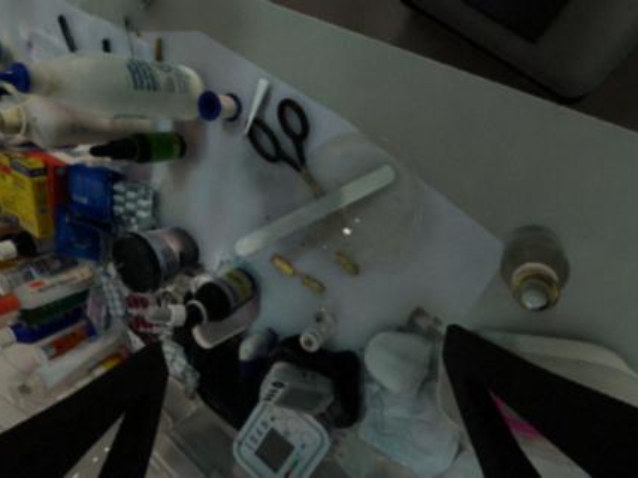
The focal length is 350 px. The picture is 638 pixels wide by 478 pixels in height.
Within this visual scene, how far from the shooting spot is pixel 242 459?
18.38 inches

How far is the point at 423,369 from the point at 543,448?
0.380 feet

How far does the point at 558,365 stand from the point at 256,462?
1.237 ft

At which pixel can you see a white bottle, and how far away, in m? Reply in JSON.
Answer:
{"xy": [96, 90], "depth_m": 0.298}

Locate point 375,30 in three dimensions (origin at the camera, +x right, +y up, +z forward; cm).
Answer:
(15.6, 58.2, 99.9)

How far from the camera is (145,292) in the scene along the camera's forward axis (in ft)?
1.423

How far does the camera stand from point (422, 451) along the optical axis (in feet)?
1.307

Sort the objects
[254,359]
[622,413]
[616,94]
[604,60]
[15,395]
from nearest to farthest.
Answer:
[622,413], [254,359], [15,395], [604,60], [616,94]

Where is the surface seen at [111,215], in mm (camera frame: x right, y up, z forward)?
(-311, 34, 517)

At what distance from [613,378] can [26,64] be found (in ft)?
1.610

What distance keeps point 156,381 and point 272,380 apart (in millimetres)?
307

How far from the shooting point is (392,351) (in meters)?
0.368

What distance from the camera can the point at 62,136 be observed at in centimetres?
36.5

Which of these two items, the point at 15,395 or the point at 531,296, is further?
the point at 15,395

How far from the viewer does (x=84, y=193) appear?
0.512 m

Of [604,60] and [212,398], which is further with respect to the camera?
[604,60]

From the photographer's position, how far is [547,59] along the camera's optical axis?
697 mm

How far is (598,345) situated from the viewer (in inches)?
11.89

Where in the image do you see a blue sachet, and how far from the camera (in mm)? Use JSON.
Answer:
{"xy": [81, 247], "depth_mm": 529}

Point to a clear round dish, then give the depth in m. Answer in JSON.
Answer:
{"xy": [356, 242], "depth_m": 0.349}
